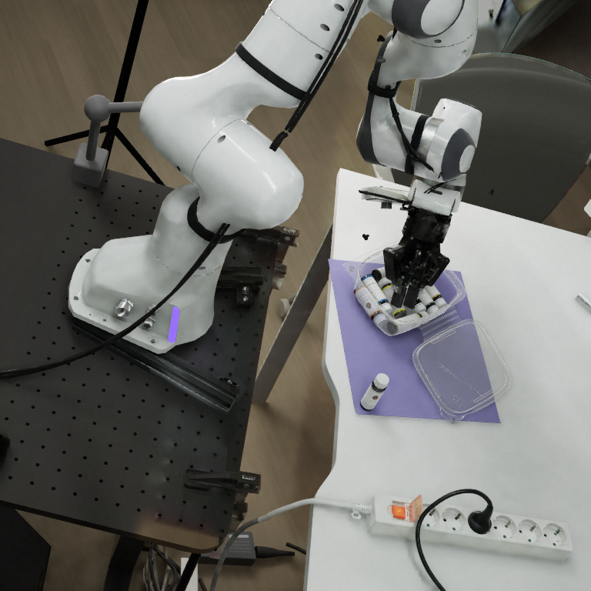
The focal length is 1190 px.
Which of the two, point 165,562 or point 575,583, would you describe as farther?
point 165,562

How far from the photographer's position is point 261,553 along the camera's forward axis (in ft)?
8.250

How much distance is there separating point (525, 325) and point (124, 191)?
2.470 ft

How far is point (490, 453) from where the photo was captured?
1940 millimetres

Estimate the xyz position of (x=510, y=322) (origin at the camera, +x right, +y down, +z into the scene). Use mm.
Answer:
(386, 49, 2139)

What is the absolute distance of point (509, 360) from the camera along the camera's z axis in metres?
2.081

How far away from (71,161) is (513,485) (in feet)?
2.995

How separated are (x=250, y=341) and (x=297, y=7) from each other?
0.599m

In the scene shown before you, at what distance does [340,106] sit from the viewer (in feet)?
11.629

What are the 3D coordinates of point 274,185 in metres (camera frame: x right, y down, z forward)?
(-0.027, -0.141, 1.519)

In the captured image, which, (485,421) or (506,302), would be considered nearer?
(485,421)

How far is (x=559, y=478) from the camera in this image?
1.950m

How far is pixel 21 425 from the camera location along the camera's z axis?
167.4cm

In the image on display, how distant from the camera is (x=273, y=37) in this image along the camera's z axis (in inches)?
58.80

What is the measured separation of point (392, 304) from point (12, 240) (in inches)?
25.22

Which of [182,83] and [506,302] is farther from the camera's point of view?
[506,302]

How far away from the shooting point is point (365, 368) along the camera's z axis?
1970 mm
